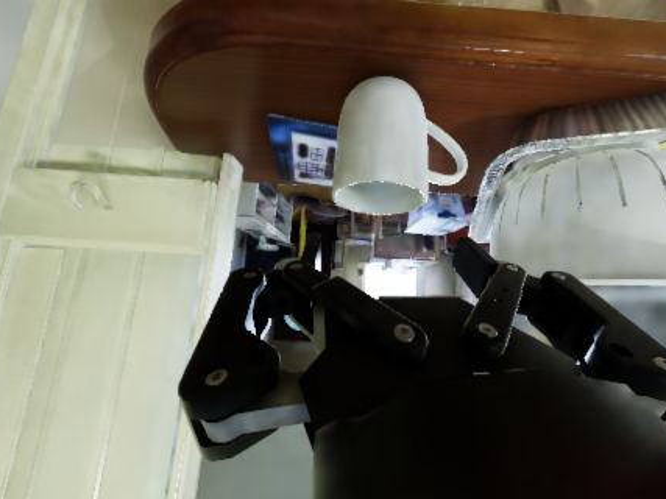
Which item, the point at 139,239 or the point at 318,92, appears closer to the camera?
the point at 318,92

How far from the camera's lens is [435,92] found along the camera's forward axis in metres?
0.223

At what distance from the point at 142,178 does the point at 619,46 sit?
0.498 metres

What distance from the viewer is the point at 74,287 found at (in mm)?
364

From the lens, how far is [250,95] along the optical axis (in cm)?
25.7

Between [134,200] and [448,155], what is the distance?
0.404 meters

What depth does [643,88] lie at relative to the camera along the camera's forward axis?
18.8 cm

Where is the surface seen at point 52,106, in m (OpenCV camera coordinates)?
(-0.379, -0.195, 0.400)

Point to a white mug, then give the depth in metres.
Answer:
(382, 161), 0.186 metres

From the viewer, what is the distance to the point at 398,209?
0.824 ft

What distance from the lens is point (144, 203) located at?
35.8 cm

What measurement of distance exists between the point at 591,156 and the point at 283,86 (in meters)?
0.307

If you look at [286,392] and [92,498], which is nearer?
[286,392]

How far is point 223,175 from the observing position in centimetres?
36.0

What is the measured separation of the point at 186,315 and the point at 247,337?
317 millimetres

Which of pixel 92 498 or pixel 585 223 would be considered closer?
pixel 585 223

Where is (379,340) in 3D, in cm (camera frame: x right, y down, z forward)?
(1.4, 2.7, 7.4)

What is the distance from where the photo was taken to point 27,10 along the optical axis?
116.8 centimetres
